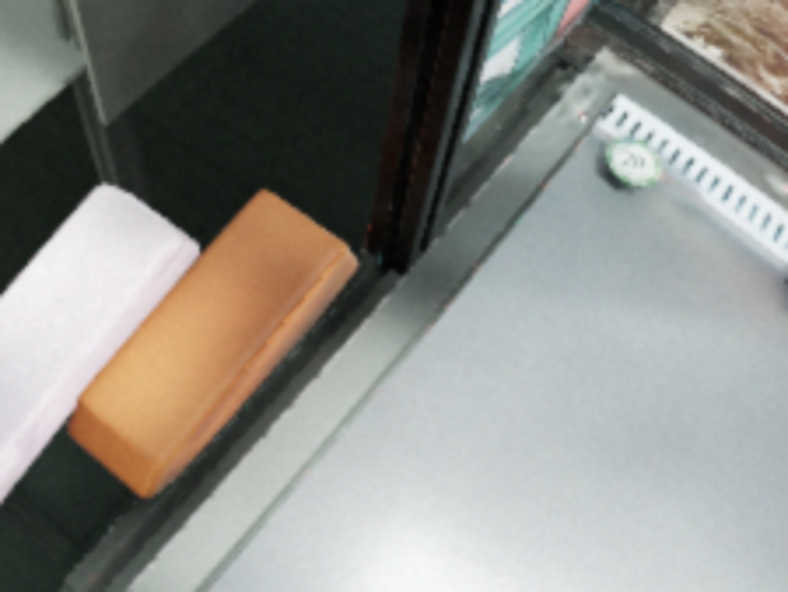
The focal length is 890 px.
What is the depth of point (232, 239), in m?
0.463
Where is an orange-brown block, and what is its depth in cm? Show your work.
Position in the image: (264, 253)
Edges: (102, 464), (314, 224)
Size in pixels = sqrt((314 - 102)^2 + (464 - 224)^2) = 320 px
Actual size ≈ 16.6 cm
Depth = focal length * actual size / size in pixels = 890 * 16.6 / 320 = 46.2 cm
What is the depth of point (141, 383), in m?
0.443
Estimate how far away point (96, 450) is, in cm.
44.9
